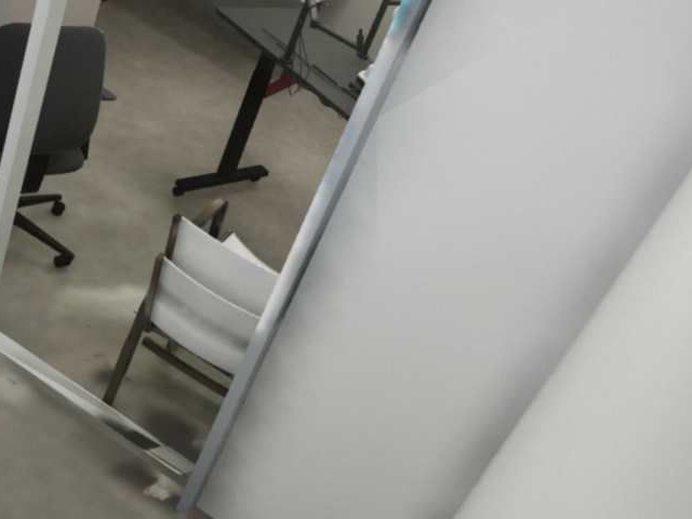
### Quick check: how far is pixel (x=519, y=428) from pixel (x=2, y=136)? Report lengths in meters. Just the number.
2.14

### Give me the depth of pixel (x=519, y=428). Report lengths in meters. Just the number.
2.41

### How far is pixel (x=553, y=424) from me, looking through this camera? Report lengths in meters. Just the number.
1.80

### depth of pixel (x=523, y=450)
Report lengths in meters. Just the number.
2.02

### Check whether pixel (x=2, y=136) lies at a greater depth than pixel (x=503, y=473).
yes

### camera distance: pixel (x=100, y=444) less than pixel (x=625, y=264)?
no

